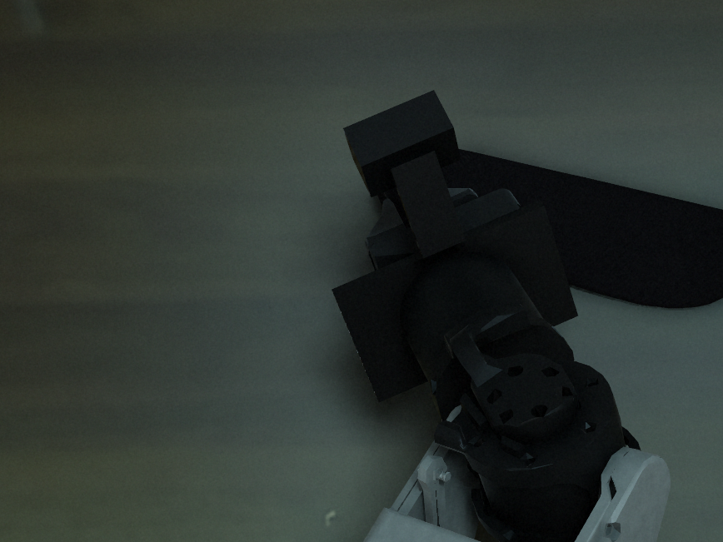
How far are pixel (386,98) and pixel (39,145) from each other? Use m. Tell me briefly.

Close to 0.19 m.

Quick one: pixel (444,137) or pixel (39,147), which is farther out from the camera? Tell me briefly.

Pixel (39,147), I'd say.

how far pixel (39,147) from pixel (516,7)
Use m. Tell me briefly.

Approximately 0.27 m.

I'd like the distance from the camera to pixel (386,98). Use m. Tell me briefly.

Roughly 0.84 m.

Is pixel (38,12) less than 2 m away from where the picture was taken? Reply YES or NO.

YES

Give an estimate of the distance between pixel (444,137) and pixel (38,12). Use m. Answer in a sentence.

I get 0.30 m.

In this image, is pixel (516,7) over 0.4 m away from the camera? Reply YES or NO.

YES

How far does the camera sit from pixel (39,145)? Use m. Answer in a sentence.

It's roughly 0.84 m from the lens.

